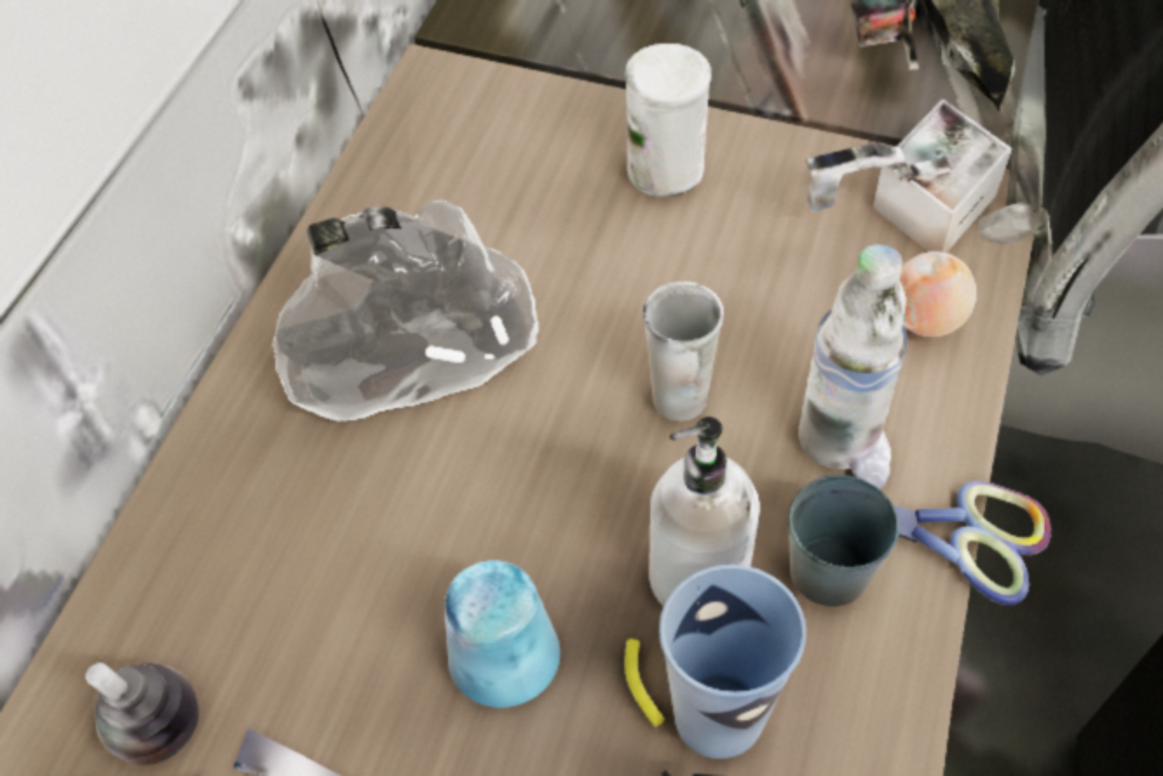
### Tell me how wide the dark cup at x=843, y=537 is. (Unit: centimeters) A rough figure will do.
7 cm

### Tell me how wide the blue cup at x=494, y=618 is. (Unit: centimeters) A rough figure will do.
7 cm

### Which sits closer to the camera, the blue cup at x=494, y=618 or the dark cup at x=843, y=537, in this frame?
The blue cup

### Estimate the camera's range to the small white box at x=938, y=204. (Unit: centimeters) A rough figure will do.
101 cm

